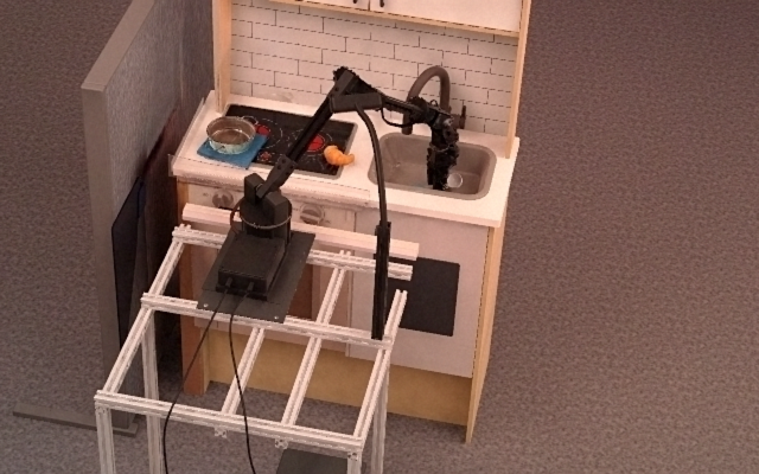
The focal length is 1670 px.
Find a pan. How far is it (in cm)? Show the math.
Location: (225, 141)
Edge pixels: (207, 135), (254, 135)
Size in the image = 254 − 207 = 47 px
True size ≈ 9.5 cm
Depth = focal length × true size ÷ size in the image = 1670 × 9.5 ÷ 47 = 337.6 cm
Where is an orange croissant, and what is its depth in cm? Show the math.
Location: (339, 157)
Edge pixels: (323, 150), (350, 163)
Size in the image = √((350 − 323)² + (163 − 150)²) = 30 px
True size ≈ 6.2 cm
Depth = focal length × true size ÷ size in the image = 1670 × 6.2 ÷ 30 = 345.1 cm
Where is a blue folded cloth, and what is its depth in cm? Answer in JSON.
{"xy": [249, 157], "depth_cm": 334.8}
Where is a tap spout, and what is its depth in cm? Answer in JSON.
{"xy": [445, 100], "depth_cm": 338.8}
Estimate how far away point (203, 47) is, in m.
3.74
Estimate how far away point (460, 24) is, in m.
3.24
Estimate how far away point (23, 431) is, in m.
3.63
